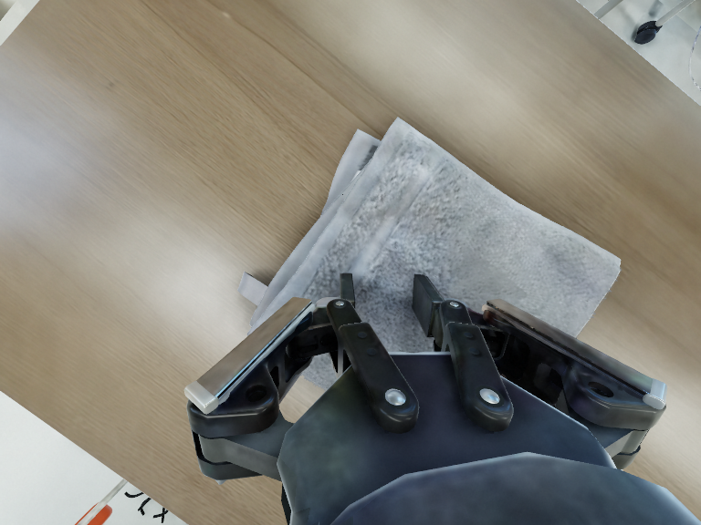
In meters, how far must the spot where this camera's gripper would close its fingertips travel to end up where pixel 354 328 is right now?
0.076

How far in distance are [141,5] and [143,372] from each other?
24.1 cm

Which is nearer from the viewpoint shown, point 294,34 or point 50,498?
point 294,34

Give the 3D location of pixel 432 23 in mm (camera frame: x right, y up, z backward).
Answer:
(56, 166, -187)

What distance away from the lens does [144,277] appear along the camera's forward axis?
0.177m

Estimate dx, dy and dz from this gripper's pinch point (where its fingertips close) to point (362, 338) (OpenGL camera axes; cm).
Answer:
(-1.5, -1.1, 7.9)

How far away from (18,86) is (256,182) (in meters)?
0.162

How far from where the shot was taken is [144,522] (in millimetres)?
853

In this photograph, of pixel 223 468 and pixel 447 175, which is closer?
pixel 223 468

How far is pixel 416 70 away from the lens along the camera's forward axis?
186 mm

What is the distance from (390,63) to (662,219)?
8.82 inches

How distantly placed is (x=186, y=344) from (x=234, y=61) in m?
0.190

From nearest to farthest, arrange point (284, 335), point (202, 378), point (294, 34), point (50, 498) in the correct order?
point (202, 378)
point (284, 335)
point (294, 34)
point (50, 498)

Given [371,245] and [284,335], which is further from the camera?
[371,245]

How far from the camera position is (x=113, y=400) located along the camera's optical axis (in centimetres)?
17.5

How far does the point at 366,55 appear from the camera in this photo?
0.184 meters

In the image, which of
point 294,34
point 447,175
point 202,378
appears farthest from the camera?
point 294,34

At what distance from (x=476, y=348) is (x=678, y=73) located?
62.36 inches

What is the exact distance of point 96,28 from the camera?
0.576ft

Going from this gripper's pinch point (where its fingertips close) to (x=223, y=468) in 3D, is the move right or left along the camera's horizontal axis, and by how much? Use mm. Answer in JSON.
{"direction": "left", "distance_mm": 55}

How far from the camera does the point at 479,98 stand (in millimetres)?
188

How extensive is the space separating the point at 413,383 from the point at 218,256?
149mm

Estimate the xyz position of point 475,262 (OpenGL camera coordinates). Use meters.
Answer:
(0.076, 0.000, -0.164)

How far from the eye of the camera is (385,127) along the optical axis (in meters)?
0.185

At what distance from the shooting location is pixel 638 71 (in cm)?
19.4

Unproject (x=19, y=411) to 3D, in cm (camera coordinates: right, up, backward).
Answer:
(-102.0, -46.0, -83.2)

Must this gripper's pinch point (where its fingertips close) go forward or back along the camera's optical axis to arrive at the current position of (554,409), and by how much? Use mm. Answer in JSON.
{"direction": "back", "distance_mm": 94}
